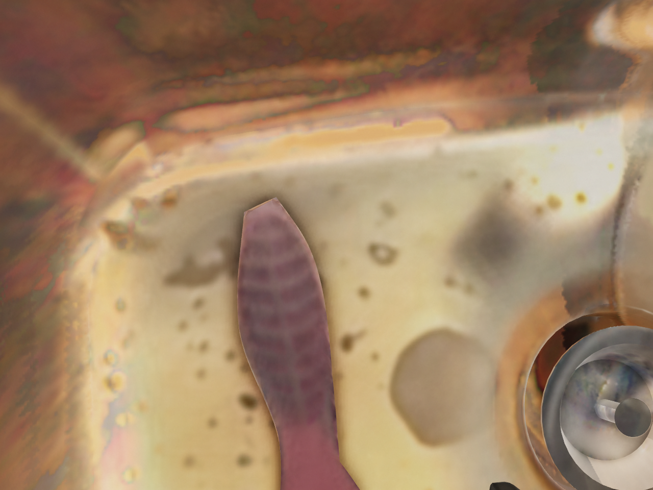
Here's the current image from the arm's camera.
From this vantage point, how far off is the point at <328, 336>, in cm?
26.7 cm

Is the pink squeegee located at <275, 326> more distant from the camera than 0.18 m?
yes

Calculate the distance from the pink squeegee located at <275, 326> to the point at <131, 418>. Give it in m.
0.064 m

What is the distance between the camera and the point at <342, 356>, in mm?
279 mm

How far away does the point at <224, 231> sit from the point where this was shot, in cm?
27.9 cm

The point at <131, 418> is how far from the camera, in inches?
10.4 in

